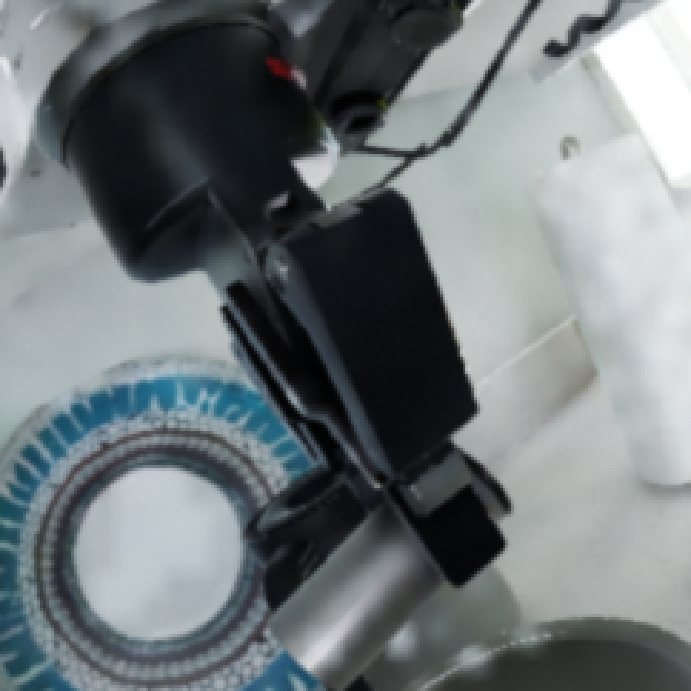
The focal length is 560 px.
The range from the camera to point (24, 558) is 47 centimeters.
In camera coordinates, point (629, 415) has a depth of 42 centimeters.
The actual distance between point (409, 432) and point (24, 558) is close to 52 centimeters.
The z-distance from the camera to point (218, 332) is 65 centimeters.
The range from the camera to point (84, 666) is 41 centimeters.
The picture puts point (289, 578) at a depth of 28 centimeters.
The distance between the lens and point (409, 432) is 12 centimeters.
Point (241, 446) appears at a camera distance of 56 centimeters.
